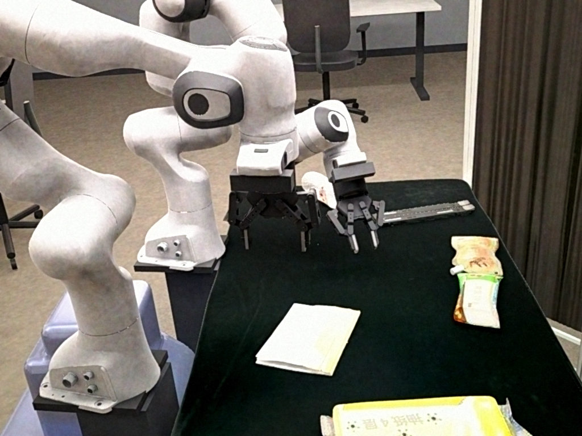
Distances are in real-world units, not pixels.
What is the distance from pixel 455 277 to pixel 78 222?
87.7cm

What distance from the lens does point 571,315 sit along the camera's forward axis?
7.199 feet

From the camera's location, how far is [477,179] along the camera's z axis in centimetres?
231.6

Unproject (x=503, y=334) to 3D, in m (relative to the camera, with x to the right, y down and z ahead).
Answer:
(0.425, 0.233, 1.312)

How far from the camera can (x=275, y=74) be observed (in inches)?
36.01

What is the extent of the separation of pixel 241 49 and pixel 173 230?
0.79 m

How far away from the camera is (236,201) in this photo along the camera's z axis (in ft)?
3.41

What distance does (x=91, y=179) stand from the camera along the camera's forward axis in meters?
1.11

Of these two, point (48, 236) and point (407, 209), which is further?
point (407, 209)

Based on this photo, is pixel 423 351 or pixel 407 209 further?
pixel 407 209

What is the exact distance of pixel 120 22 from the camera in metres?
1.00

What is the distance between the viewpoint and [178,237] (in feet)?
5.29

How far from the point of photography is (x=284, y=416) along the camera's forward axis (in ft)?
3.77

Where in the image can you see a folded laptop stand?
(458,209)

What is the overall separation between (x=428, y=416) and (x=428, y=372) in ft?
0.65

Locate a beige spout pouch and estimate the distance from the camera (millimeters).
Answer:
(482, 258), 1541 millimeters

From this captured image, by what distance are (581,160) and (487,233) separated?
20.00 inches

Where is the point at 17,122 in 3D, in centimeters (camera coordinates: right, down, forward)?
(-43.9, -15.3, 105.4)

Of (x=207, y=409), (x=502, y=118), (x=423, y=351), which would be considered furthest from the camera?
(x=502, y=118)

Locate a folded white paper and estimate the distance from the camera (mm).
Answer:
(320,353), 1287 mm
